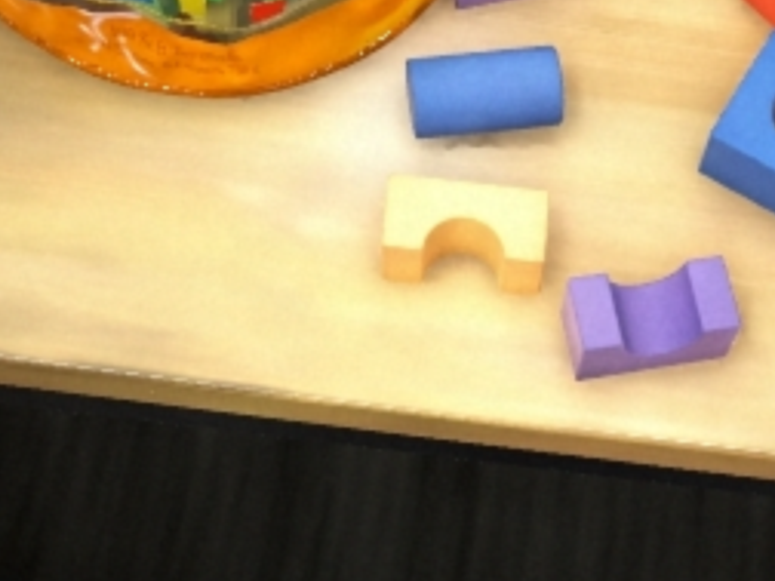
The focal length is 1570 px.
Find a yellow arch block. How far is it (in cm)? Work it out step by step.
Position in the image: (499, 241)
Opposite edges: (384, 226), (546, 243)
Span in the image = sqrt((546 - 384)**2 + (243 - 226)**2) = 163 px
True span ~ 7.6 cm
Depth = focal length * true span / span in the image = 1570 * 7.6 / 163 = 73.2 cm
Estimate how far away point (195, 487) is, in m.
1.754
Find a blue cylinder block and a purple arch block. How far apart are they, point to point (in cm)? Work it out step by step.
Blue cylinder block: pixel (475, 109), depth ~ 76.7 cm
Purple arch block: pixel (604, 339), depth ~ 71.8 cm
Gap in the image plane ~ 13.0 cm
Depth gap = 76.7 - 71.8 = 4.9 cm
Total distance = sqrt(gap in the image plane**2 + depth gap**2) = sqrt(13.0**2 + 4.9**2) = 13.9 cm
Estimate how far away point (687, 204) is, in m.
0.796
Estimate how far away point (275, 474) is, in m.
1.772
